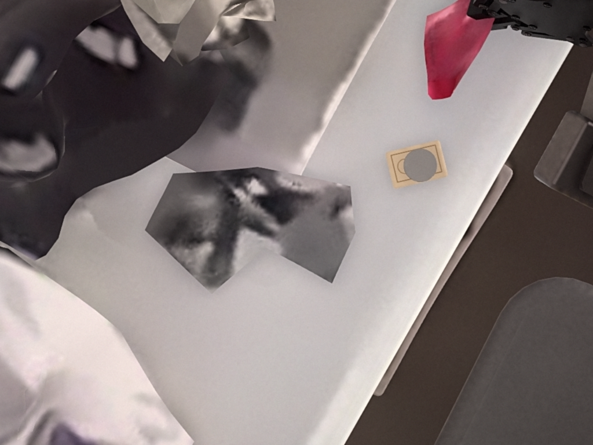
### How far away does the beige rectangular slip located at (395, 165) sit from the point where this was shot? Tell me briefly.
About 146 cm.

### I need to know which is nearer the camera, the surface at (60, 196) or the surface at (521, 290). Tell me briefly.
Closer: the surface at (60, 196)

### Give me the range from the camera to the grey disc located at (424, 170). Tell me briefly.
Estimated at 145 cm.

